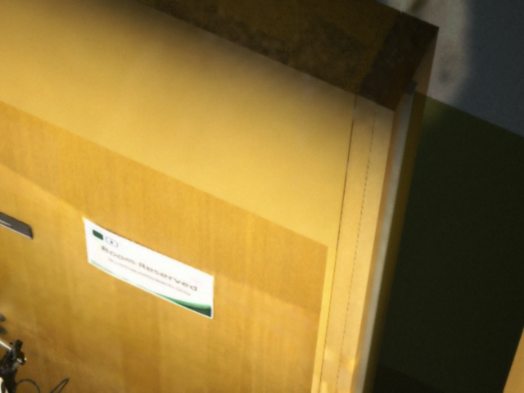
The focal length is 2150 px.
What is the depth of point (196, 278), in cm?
439.4
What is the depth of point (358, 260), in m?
3.703
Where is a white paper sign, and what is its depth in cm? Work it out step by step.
Location: (155, 265)
Edge pixels: (86, 241), (212, 298)
Apparent size = √((212 - 86)² + (298 - 241)²) = 138 px
True size ≈ 29.6 cm
Depth = focal length × true size / apparent size = 2150 × 29.6 / 138 = 461.2 cm
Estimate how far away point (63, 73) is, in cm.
363.2
